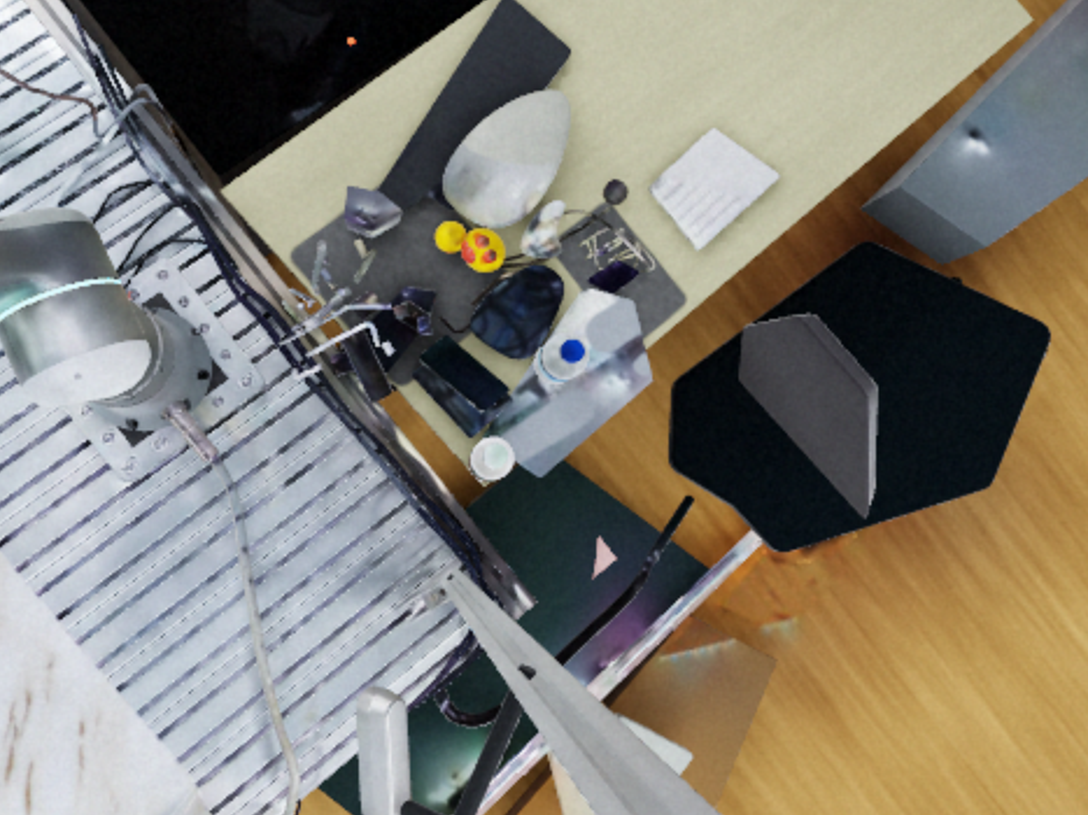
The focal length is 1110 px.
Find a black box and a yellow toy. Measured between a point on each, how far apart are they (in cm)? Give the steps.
Black box: pixel (485, 394), depth ≈ 155.9 cm
Yellow toy: pixel (478, 250), depth ≈ 156.7 cm
Gap in the image plane ≈ 20.4 cm
Depth gap = 156.7 - 155.9 = 0.8 cm
Straight-line distance = √(gap in the image plane² + depth gap²) = √(20.4² + 0.8²) = 20.4 cm
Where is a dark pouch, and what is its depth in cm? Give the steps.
Pixel: (523, 308)
Edges: (493, 348), (547, 268)
Size in the image = √((547 - 493)² + (348 - 268)²) = 97 px
Real size ≈ 14.4 cm
Depth = focal length · real size / size in the image = 1110 · 14.4 / 97 = 164.8 cm
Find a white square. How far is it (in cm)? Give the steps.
Pixel: (716, 194)
Edges: (684, 153), (738, 213)
Size in the image = √((738 - 684)² + (213 - 153)²) = 81 px
Real size ≈ 12.4 cm
Depth = focal length · real size / size in the image = 1110 · 12.4 / 81 = 169.9 cm
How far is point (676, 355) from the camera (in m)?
2.420
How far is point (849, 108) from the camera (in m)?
1.780
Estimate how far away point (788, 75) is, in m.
1.764
